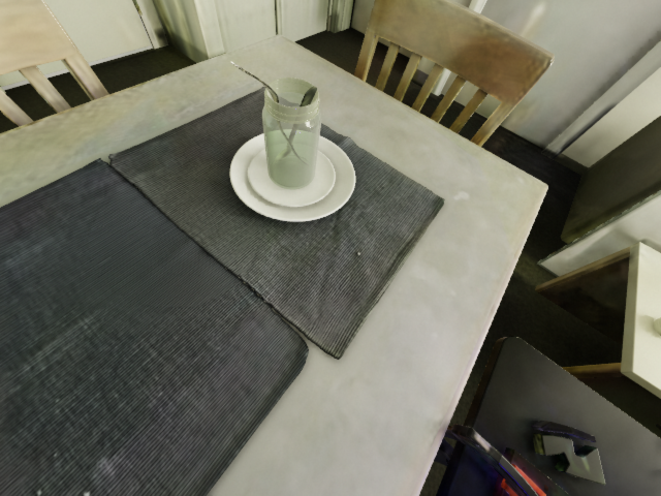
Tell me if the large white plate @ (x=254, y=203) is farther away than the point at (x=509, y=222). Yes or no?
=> No
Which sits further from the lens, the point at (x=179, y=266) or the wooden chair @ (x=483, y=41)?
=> The wooden chair @ (x=483, y=41) lies farther out.
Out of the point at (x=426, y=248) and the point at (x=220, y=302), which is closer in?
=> The point at (x=220, y=302), by the look of it.
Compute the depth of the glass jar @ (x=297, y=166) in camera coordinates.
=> Depth: 0.348 meters.
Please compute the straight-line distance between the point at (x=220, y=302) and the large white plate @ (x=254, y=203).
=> Close to 0.146 meters.
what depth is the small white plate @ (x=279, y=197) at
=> The small white plate @ (x=279, y=197) sits about 0.377 meters away.
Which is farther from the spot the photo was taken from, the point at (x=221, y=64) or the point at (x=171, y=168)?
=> The point at (x=221, y=64) is farther.
